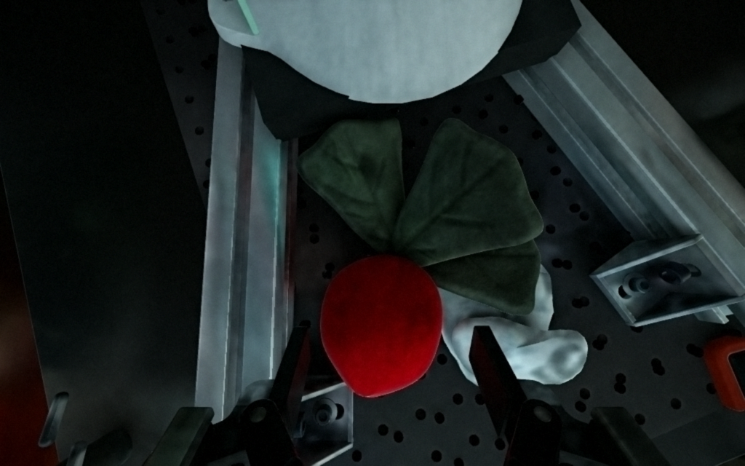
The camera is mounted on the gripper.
Operator: what correction lines the end effector up with the red plush radish at x=467, y=175? horizontal and vertical
Measure in centimetres. Just the number. Count right and up as positive.
Robot: (3.4, 7.5)
Operator: My camera shows the point at x=10, y=82; should I move up or down in this frame to point straight at it?
Robot: up
Operator: What lateral and vertical jog brings the TCP onto the line toward the point at x=366, y=281 in centimetres? Just the number. Positive means right and up.
Robot: (-1.2, 2.3)
Operator: Exercise: find the lateral displacement from the fingertips to the point at x=10, y=82. Measure in centimetres. Just the number. Use signs: + is right.
Robot: -29.0
Operator: How far to go forward till I'm level with the red plush radish at x=467, y=175 in centimetres? Just the number.
Robot: 1.6
Operator: How much up-down offset separates the point at x=716, y=394 from the TCP's approach line in the tool frame in centimetres? Just the number. Positive means up.
Robot: -6.2
